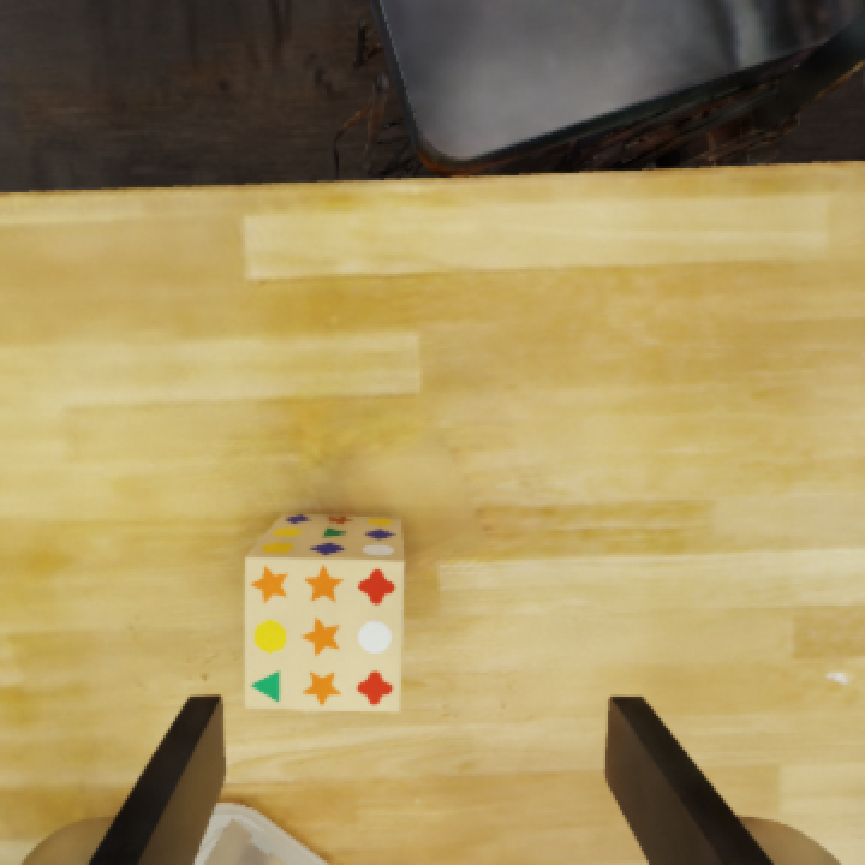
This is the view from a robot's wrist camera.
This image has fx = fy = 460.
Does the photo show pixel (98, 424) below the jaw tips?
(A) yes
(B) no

(B)

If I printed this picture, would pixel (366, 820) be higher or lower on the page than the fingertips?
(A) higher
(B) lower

(B)

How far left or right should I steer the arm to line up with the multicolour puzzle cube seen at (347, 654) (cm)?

2.0 centimetres to the left

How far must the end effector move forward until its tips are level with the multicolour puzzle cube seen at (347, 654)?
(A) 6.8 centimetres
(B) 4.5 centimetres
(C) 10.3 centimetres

(B)

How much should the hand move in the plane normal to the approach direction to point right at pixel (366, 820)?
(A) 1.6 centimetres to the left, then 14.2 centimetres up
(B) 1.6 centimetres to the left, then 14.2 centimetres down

(B)

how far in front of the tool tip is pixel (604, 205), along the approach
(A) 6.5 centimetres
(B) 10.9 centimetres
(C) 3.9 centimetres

(B)

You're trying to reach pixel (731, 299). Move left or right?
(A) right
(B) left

(A)

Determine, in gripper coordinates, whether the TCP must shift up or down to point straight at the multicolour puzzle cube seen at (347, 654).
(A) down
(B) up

(A)

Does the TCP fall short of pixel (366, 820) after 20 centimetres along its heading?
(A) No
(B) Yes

(A)

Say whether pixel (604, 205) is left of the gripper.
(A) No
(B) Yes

(A)

